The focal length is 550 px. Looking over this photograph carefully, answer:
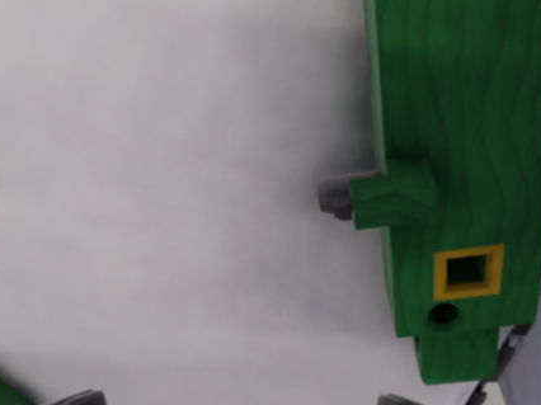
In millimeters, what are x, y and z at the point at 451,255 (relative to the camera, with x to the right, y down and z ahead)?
(48, 14, 145)

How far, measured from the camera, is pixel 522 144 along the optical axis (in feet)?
0.416

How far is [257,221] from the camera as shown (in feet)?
0.566

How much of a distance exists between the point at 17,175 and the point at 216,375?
0.106 m

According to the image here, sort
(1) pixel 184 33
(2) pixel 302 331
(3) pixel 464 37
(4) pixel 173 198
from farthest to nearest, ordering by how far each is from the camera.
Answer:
1. (2) pixel 302 331
2. (4) pixel 173 198
3. (1) pixel 184 33
4. (3) pixel 464 37

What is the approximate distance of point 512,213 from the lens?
13.7 cm

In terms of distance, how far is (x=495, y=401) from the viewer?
1419mm

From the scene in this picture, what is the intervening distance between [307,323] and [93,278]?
77mm

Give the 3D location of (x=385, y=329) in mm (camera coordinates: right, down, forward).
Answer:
(42, 47, 198)

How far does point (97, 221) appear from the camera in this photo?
174 millimetres

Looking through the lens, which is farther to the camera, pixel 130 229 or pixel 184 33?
pixel 130 229

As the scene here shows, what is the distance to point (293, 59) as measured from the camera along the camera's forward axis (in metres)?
0.144

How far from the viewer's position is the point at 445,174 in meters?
0.131

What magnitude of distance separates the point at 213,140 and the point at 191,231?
0.034m

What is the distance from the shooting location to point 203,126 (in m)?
0.155

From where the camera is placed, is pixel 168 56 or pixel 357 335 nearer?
pixel 168 56
